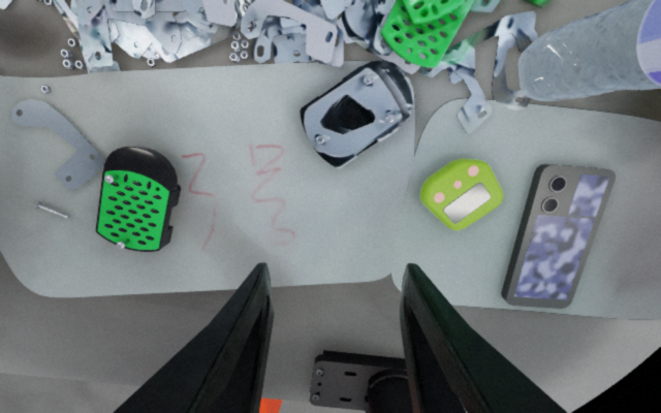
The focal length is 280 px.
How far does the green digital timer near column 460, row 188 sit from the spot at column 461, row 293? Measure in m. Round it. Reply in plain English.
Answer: Roughly 0.14 metres in a straight line.
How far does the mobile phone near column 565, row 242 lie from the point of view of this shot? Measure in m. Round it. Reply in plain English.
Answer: Maybe 0.30 metres.
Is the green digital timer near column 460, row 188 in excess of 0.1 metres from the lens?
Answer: Yes
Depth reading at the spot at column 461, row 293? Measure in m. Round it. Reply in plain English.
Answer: Roughly 0.33 metres from the viewpoint.
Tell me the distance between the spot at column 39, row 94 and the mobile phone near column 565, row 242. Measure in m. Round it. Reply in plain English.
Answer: Roughly 0.55 metres.
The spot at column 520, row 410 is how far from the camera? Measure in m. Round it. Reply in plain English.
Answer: The camera is 0.06 metres from the spot at column 520, row 410.
